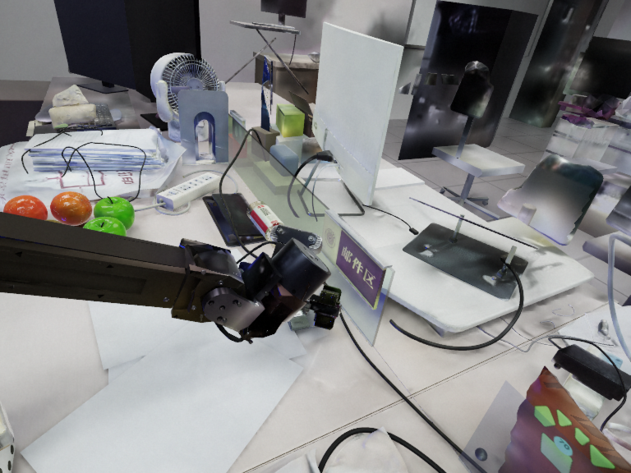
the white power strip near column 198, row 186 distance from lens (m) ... 0.999
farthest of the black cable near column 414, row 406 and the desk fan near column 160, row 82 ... desk fan
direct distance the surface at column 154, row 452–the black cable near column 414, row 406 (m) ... 0.352
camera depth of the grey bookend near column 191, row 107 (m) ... 1.115
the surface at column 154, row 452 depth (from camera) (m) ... 0.443
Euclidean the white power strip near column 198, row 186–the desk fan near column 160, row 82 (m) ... 0.477
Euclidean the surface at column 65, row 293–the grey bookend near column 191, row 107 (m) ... 0.946
